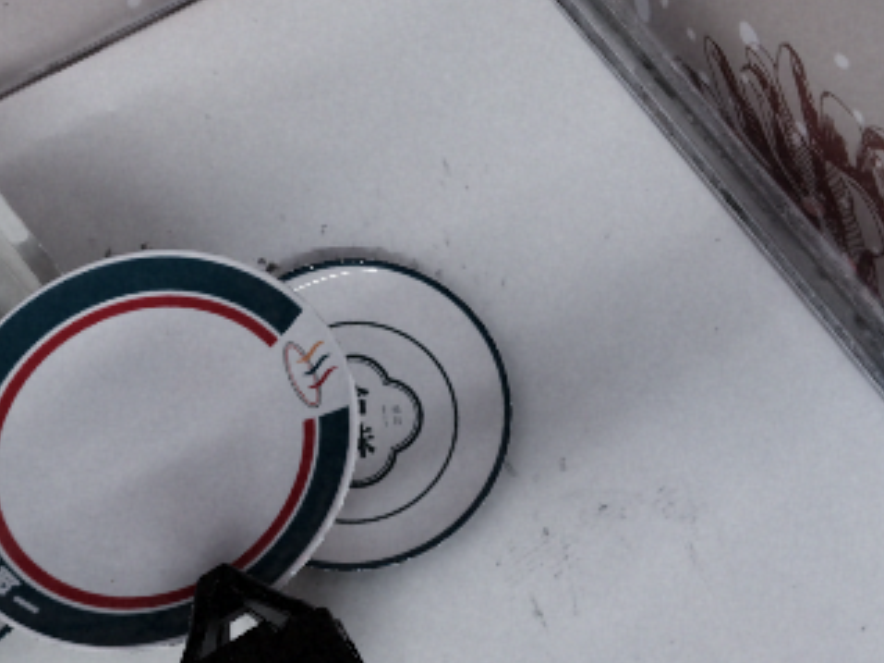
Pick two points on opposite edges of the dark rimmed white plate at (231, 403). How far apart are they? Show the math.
Physical size ≈ 15.2 cm
Edges: (49, 283), (210, 571)
Apparent size = √((210 - 49)² + (571 - 283)²) = 330 px
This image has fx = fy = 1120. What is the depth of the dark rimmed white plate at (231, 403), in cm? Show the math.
Depth = focal length × physical size / apparent size = 1120 × 15.2 / 330 = 51.6 cm
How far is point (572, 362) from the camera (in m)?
0.676
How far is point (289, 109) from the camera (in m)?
0.712
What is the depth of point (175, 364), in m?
0.510
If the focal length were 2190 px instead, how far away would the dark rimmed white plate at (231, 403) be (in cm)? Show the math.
Depth = focal length × physical size / apparent size = 2190 × 15.2 / 330 = 100.9 cm
